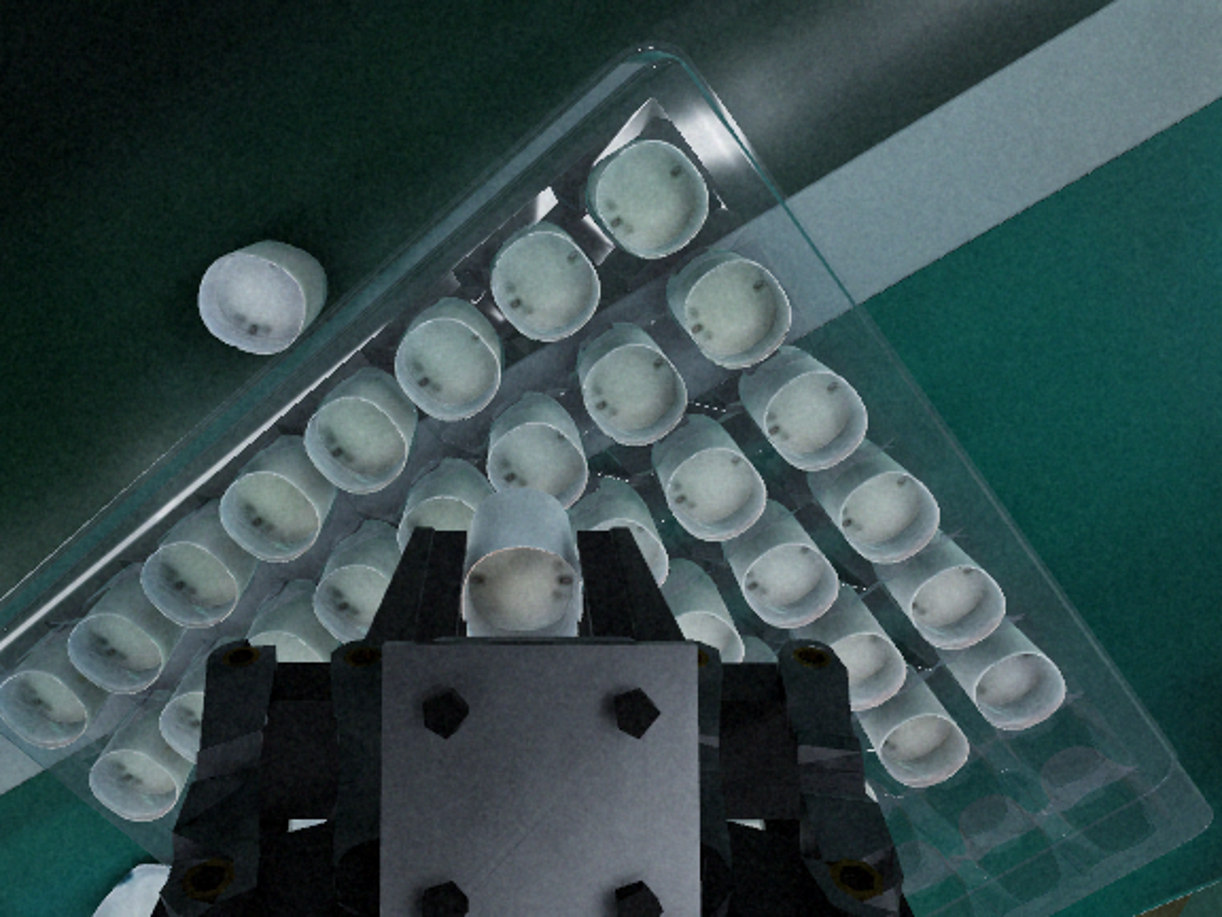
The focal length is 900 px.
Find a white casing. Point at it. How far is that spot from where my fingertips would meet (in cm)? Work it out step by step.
Where the fingertips would meet: pixel (521, 575), depth ~ 20.7 cm
White casing: pixel (650, 172), depth ~ 24.6 cm
Forward = object depth - fingertip depth = 24.6 - 20.7 = 3.9 cm
Right of the fingertips ~ 3.6 cm
Down from the fingertips ~ -10.5 cm
Total distance = sqrt(forward**2 + right**2 + down**2) = sqrt(3.9**2 + 3.6**2 + (-10.5)**2) = 11.8 cm
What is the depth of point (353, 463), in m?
0.276
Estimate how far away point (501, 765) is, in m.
0.076
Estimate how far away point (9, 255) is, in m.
0.283
